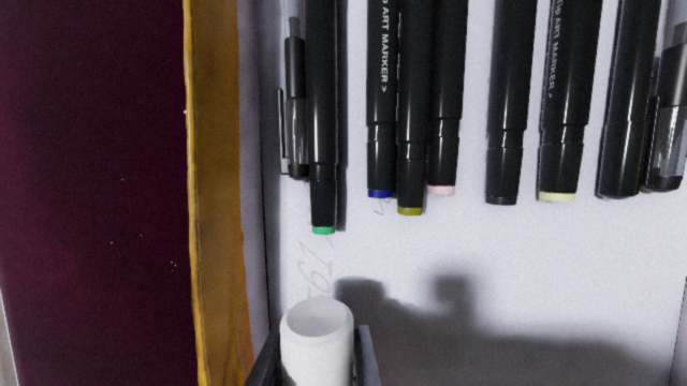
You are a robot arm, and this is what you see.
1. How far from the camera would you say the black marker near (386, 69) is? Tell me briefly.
Estimated at 9.6 centimeters.
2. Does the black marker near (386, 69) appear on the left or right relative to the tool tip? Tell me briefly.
Going by the photo, right.
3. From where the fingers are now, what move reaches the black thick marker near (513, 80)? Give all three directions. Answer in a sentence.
8.4 centimeters right, 11.5 centimeters up and 1.9 centimeters forward to get there.
